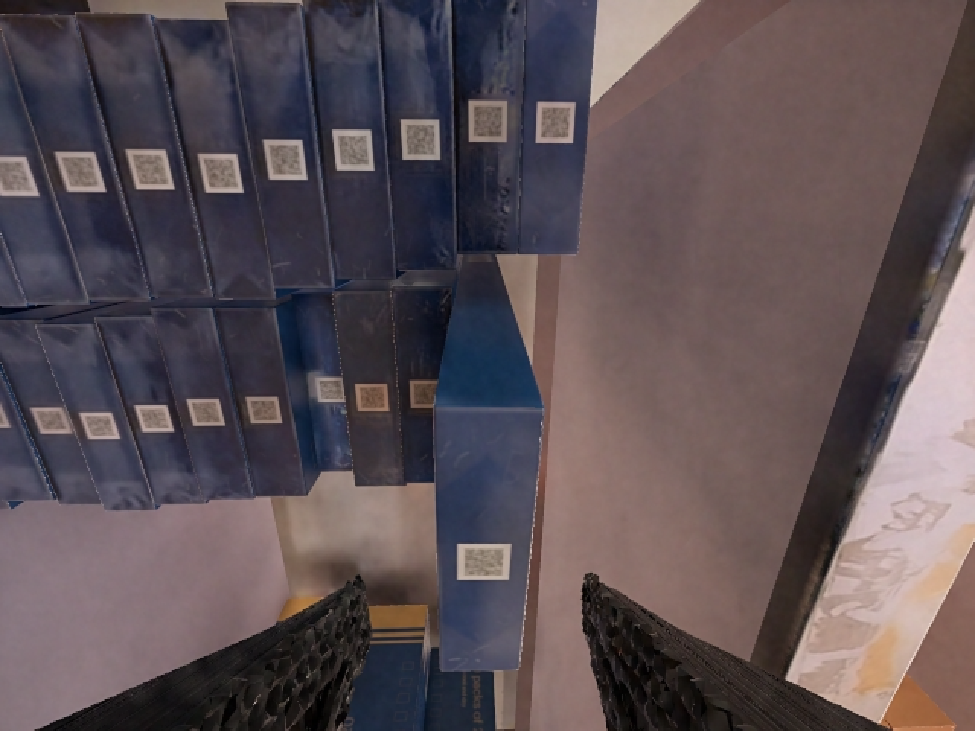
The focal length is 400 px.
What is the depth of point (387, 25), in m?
0.146
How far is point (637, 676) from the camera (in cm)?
7.1
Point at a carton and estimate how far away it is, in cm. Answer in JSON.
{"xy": [351, 108], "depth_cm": 15.4}
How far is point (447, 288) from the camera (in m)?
0.173
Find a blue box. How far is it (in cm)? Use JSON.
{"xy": [363, 411], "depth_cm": 19.3}
